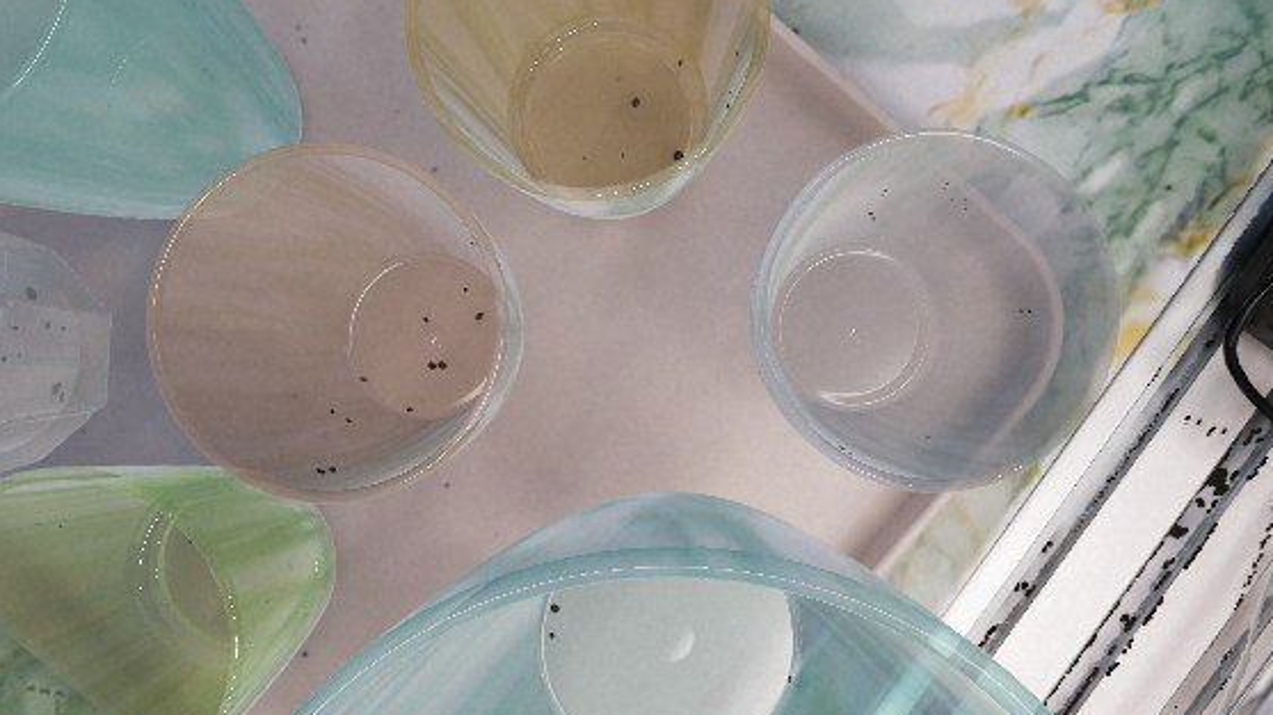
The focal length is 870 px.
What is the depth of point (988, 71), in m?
0.26
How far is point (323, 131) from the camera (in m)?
0.25
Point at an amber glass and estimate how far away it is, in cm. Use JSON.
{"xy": [545, 12], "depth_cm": 23.2}
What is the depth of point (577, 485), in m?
0.26
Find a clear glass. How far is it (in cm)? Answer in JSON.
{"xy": [910, 284], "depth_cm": 24.9}
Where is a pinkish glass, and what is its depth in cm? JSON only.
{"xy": [321, 394], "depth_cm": 23.2}
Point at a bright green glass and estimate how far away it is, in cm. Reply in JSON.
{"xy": [103, 677], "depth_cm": 22.3}
